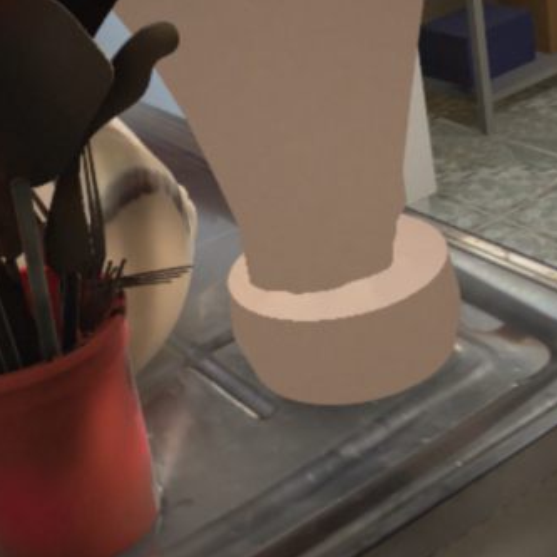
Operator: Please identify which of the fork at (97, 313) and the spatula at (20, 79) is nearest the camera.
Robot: spatula
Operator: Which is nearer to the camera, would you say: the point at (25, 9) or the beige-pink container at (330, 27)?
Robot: point at (25, 9)
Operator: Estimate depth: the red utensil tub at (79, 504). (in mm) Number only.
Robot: 523
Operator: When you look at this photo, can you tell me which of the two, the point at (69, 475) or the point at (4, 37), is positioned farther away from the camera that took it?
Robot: point at (69, 475)
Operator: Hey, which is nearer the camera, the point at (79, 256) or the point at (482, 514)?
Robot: point at (79, 256)
